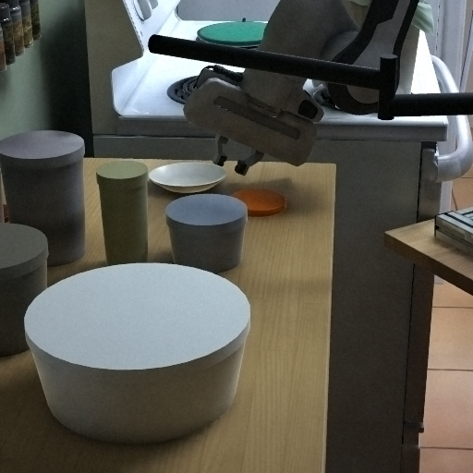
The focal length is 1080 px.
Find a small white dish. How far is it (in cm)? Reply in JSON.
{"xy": [194, 174], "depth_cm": 166.4}
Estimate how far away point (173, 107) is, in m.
2.002
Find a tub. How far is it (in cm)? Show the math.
Position in the image: (127, 198)
Opposite edges: (101, 213), (147, 213)
Size in the image = 147 − 101 = 46 px
Actual size ≈ 5.7 cm
Depth = focal length × actual size / size in the image = 1080 × 5.7 / 46 = 133.8 cm
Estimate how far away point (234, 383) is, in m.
1.072
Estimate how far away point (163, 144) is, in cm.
195.8
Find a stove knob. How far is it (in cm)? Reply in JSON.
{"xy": [140, 7], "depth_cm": 192.5}
